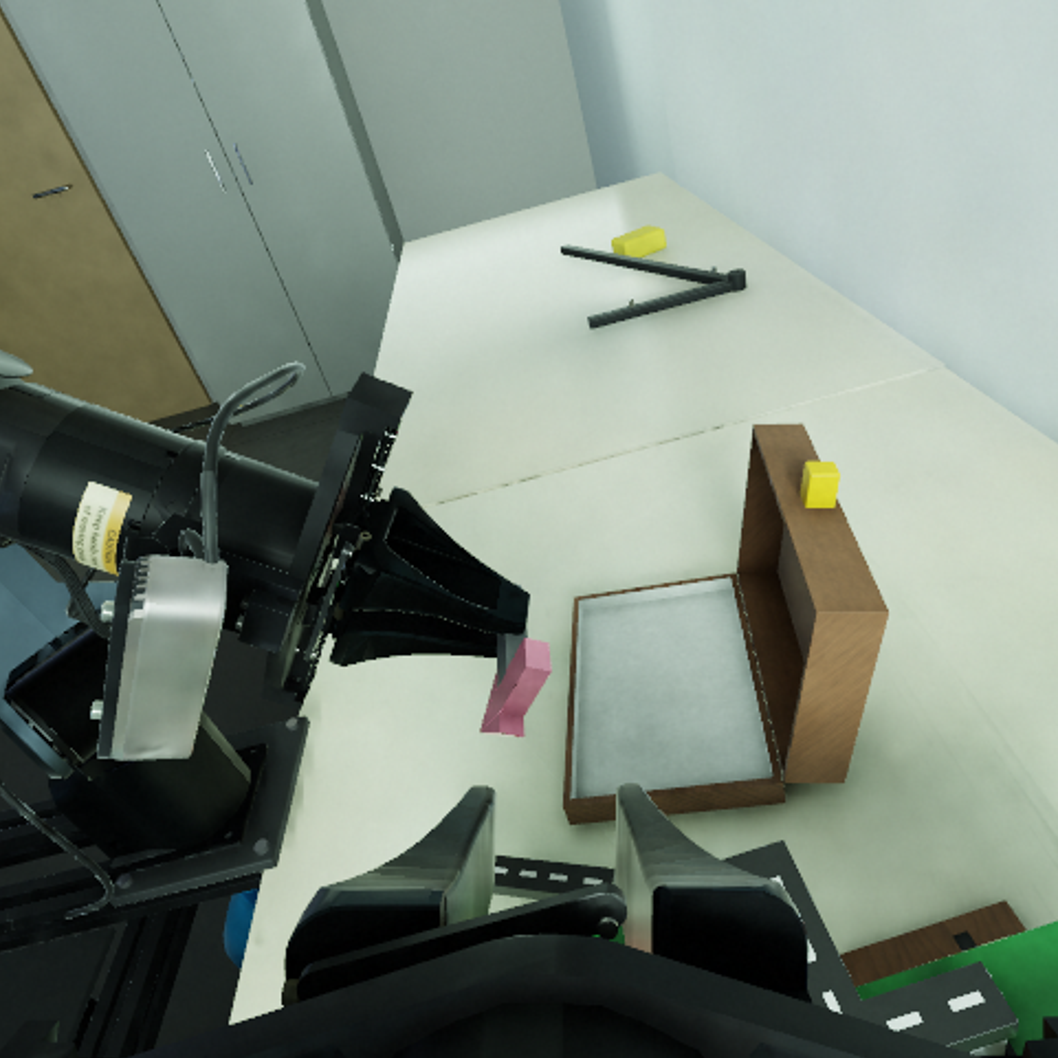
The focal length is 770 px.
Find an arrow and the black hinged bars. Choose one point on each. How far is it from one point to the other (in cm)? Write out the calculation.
Arrow: pixel (524, 678), depth ≈ 27.8 cm
Black hinged bars: pixel (715, 284), depth ≈ 118.4 cm
Offset in the image plane ≈ 47.1 cm
Depth offset = 118.4 - 27.8 = 90.6 cm
Straight-line distance = sqrt(offset in the image plane^2 + depth offset^2) = sqrt(47.1^2 + 90.6^2) = 102.1 cm
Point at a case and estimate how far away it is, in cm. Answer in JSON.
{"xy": [711, 733], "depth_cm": 51.5}
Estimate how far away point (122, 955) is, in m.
0.507
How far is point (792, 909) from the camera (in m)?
0.122
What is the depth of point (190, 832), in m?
0.496
